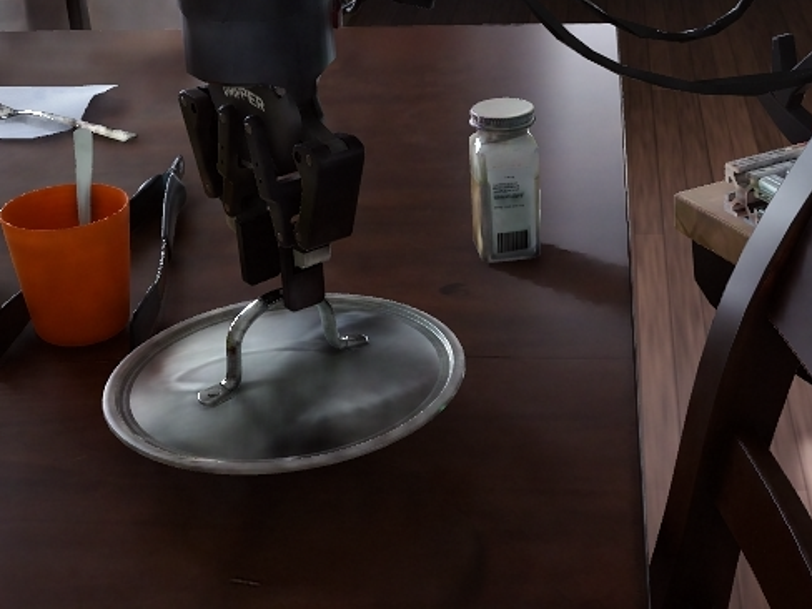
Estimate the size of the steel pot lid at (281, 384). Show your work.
True span ≈ 19.2 cm
Endpoints: (118, 439), (448, 329)
Span in the image = √((448 − 118)² + (439 − 329)²) = 348 px
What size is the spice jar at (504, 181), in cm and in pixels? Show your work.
True span ≈ 9.0 cm
Endpoints: (503, 133), (508, 260)
Span in the image = √((508 − 503)² + (260 − 133)²) = 127 px
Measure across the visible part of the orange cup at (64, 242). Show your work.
True span ≈ 10.4 cm
Endpoints: (64, 185), (64, 345)
Span in the image = 345 − 185 = 160 px
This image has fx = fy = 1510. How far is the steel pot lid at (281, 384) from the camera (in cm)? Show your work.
Depth = focal length × true span ÷ span in the image = 1510 × 19.2 ÷ 348 = 83.3 cm
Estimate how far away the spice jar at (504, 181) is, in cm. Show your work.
Depth = focal length × true span ÷ span in the image = 1510 × 9.0 ÷ 127 = 107.0 cm
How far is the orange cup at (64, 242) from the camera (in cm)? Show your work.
Depth = focal length × true span ÷ span in the image = 1510 × 10.4 ÷ 160 = 98.2 cm
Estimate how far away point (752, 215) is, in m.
1.042
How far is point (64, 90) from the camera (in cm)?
141.0
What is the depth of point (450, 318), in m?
0.958
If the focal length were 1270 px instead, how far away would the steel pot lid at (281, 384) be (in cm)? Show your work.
Depth = focal length × true span ÷ span in the image = 1270 × 19.2 ÷ 348 = 70.1 cm
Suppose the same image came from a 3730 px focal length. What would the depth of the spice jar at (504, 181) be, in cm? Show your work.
Depth = focal length × true span ÷ span in the image = 3730 × 9.0 ÷ 127 = 264.3 cm
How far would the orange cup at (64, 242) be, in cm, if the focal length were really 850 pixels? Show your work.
Depth = focal length × true span ÷ span in the image = 850 × 10.4 ÷ 160 = 55.2 cm
